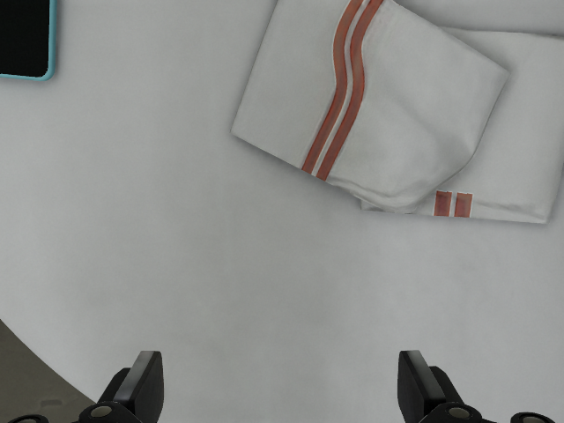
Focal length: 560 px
To be in line with the white dish towel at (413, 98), the fingertips should slide 9.7 cm right.
Aligning the claw with the point at (493, 70) in the gripper's own frame takes 15.8 cm right and 11.9 cm up.
From the end effector fingertips to the point at (448, 314) it is 29.6 cm.
In the camera picture, the vertical way to aim at the white dish towel is up.
